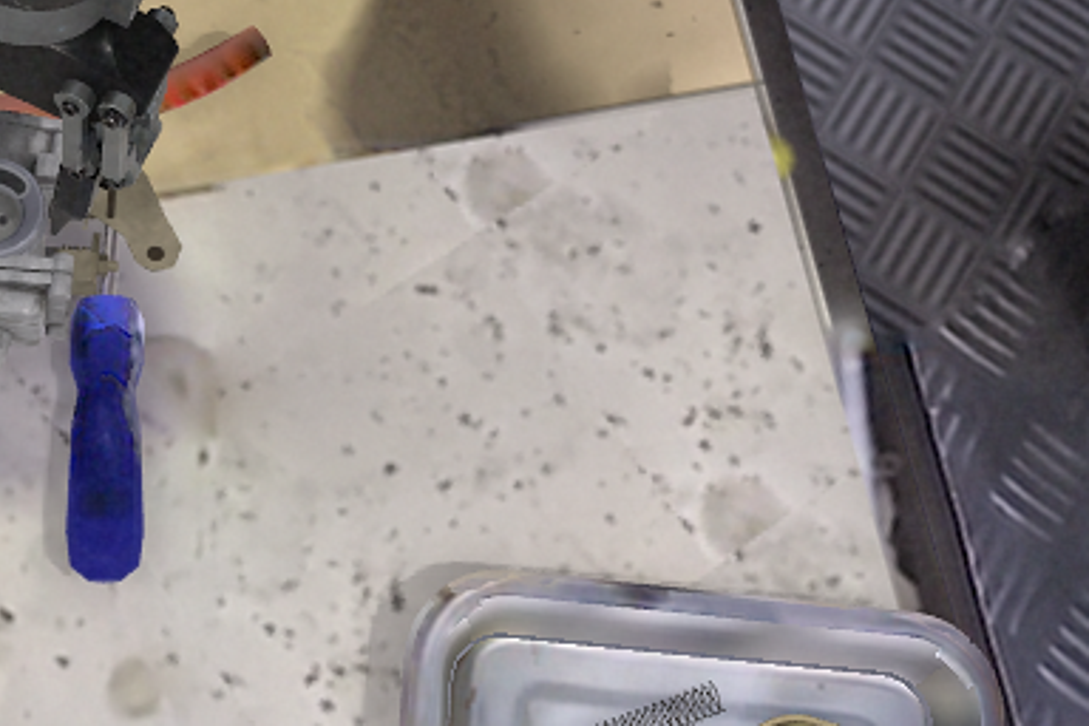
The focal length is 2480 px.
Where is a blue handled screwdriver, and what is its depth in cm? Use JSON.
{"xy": [112, 341], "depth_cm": 86.0}
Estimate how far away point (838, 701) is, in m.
0.886
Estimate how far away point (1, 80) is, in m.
0.722
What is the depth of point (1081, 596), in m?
0.911
